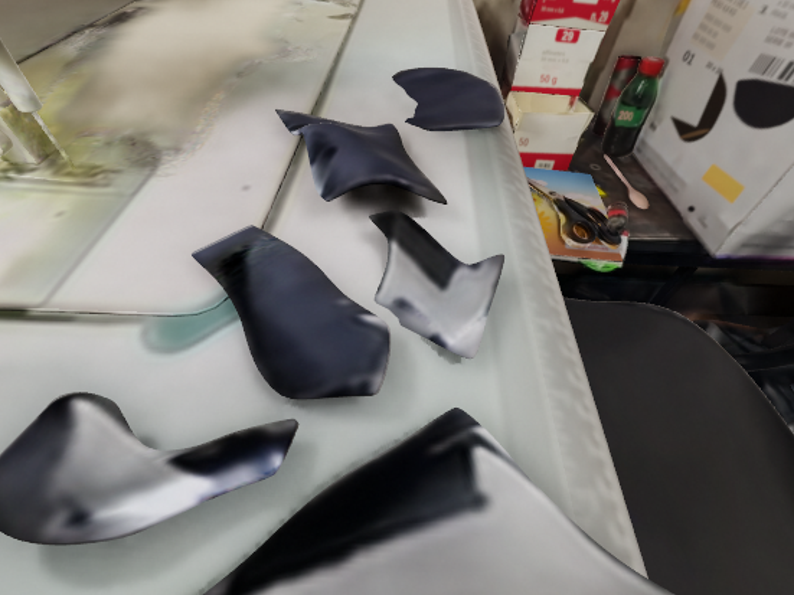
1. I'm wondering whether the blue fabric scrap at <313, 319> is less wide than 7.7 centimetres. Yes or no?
Yes.
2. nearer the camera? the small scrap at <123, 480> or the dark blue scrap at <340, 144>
The small scrap.
